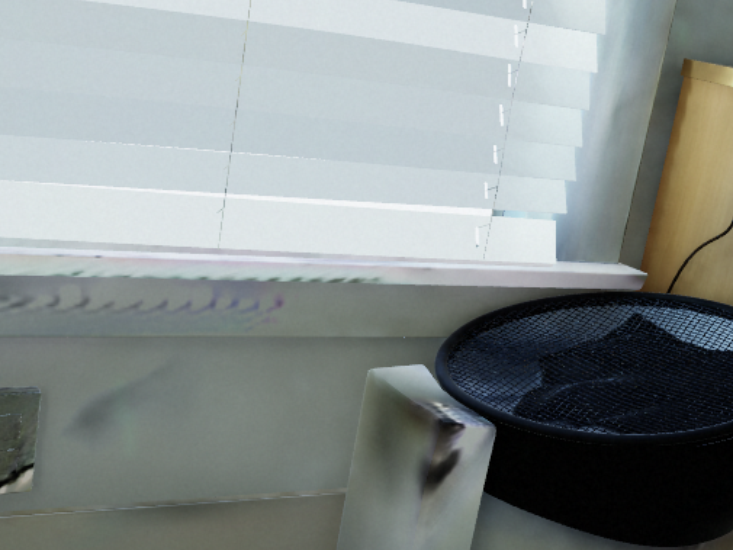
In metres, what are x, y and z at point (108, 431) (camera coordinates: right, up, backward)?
(-0.286, -0.174, -1.330)

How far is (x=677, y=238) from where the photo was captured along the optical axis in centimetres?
153.2

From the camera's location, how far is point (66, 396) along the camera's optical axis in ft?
4.251

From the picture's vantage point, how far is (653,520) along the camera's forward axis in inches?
45.85

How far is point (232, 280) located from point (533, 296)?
0.409 meters

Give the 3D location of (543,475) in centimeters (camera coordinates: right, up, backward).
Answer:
(17.8, -20.2, -118.6)

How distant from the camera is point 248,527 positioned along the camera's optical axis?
1.435m

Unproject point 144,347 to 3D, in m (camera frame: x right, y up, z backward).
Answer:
(-0.244, -0.080, -1.322)

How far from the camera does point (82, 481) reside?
1.333 meters

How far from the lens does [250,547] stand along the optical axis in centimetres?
144.6

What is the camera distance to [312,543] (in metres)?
1.487

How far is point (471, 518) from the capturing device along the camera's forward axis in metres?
1.211

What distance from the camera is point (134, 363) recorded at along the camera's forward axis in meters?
1.321
